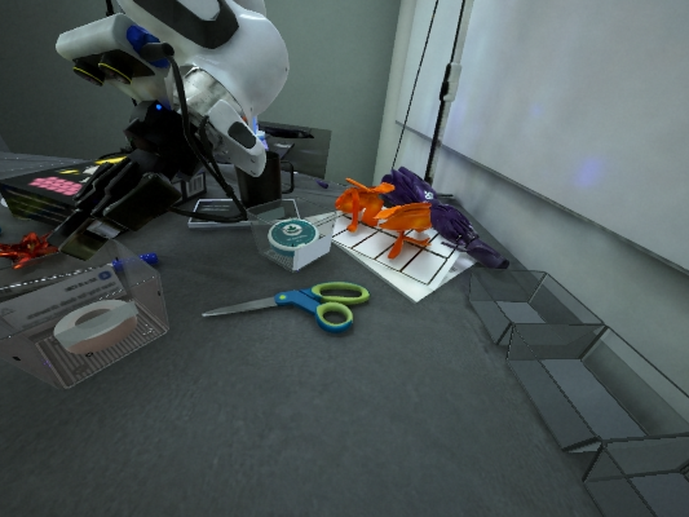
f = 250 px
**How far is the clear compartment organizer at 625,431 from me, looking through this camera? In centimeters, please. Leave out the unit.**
21.2

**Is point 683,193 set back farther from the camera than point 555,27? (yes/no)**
No.

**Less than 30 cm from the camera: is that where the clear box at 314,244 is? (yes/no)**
No.

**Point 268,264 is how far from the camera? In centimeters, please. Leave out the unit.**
40.1

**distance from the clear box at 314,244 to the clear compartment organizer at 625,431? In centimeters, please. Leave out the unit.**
40.6

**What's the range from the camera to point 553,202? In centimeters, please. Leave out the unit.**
39.5

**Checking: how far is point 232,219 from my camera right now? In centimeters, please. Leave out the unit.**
30.2

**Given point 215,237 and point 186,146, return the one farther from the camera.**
point 215,237

